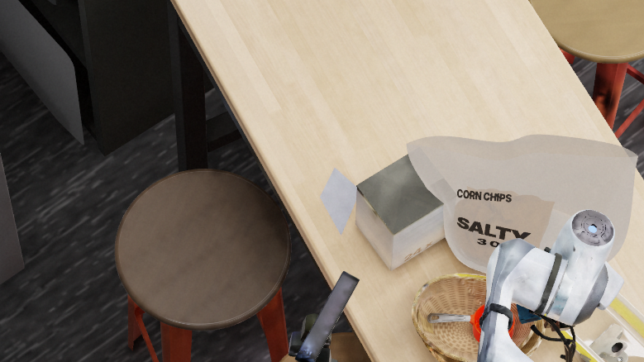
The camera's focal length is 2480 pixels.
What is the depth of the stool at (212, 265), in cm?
473.2
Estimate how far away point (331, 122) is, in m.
4.572
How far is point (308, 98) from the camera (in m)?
4.594
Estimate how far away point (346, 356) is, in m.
4.691
